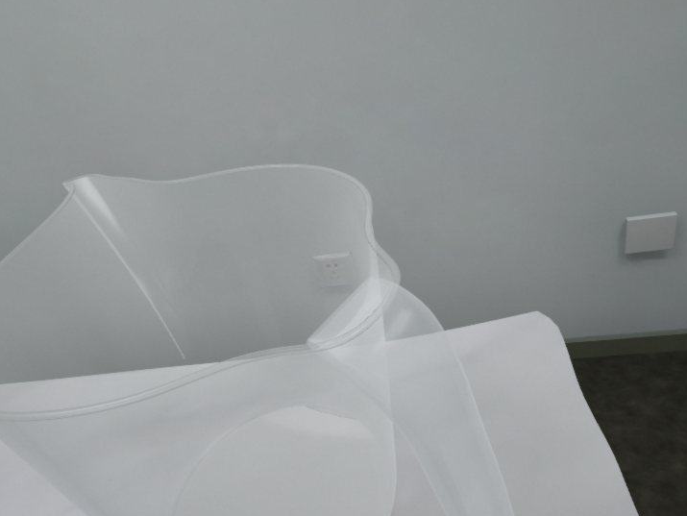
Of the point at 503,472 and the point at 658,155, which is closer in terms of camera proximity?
the point at 503,472

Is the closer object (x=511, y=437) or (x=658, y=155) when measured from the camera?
(x=511, y=437)

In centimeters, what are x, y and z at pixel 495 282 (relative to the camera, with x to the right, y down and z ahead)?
(34.2, 5.4, 112.0)

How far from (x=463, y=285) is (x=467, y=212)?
0.187m

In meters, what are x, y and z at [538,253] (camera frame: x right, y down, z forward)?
(0.420, -0.010, 1.067)

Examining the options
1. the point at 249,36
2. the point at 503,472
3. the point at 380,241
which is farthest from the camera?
the point at 380,241

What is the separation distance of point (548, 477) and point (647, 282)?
1.024 meters

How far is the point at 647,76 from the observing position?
85.6 centimetres

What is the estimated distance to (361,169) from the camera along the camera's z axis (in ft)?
3.323

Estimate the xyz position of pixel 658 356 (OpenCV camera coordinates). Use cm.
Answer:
(73.3, 23.0, 115.1)

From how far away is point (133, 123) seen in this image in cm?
101.9

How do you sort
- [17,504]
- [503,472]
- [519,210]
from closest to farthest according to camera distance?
[503,472] < [17,504] < [519,210]

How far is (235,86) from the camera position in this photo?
953 mm

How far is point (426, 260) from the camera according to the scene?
1112 mm

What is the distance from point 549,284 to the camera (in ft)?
3.633

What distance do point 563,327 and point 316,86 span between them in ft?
2.554

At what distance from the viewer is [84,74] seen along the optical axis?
3.202 feet

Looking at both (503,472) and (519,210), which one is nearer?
(503,472)

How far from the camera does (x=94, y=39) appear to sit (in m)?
0.938

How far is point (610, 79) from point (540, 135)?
5.64 inches

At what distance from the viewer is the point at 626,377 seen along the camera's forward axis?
1.123 metres

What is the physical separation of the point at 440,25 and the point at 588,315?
28.41 inches

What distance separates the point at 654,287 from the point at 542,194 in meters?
0.350
